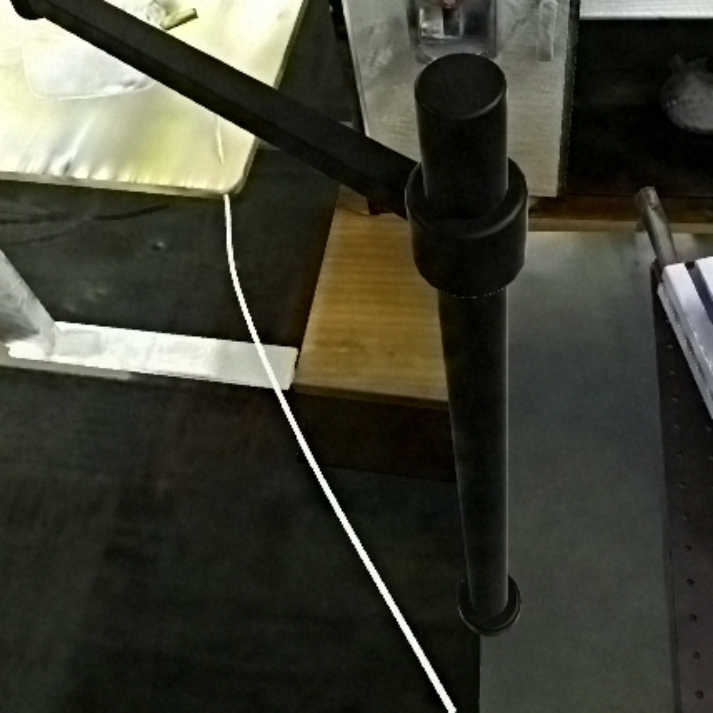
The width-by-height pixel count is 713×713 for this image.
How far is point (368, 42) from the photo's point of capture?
1161 mm

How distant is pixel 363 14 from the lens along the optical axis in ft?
3.671

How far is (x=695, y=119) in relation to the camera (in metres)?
1.360

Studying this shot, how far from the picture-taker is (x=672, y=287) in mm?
809

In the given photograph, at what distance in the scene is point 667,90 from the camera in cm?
138.8

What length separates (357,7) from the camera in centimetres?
111.1

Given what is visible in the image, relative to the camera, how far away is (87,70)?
112.8cm
